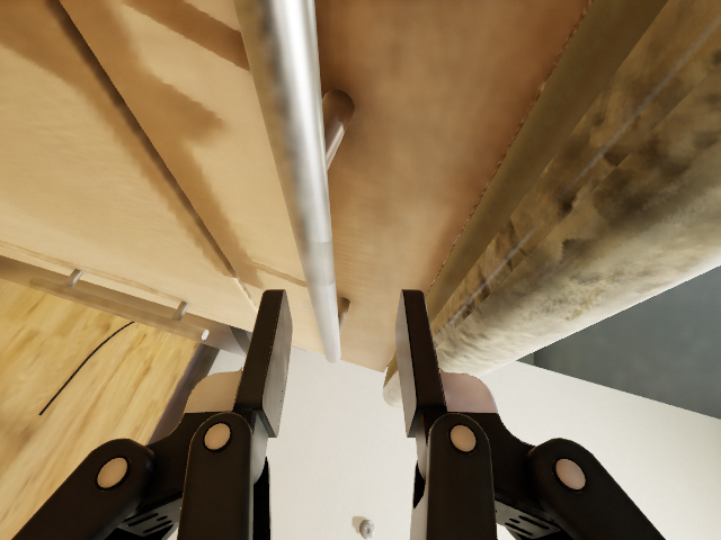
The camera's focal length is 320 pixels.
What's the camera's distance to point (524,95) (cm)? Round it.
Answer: About 7 cm from the camera.
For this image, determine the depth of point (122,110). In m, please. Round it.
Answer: The depth is 0.11 m.
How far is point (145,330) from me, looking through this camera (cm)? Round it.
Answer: 112 cm.
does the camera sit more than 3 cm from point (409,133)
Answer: yep
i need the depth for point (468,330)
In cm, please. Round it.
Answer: It's about 11 cm away.
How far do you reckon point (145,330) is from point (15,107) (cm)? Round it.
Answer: Best guess: 122 cm.
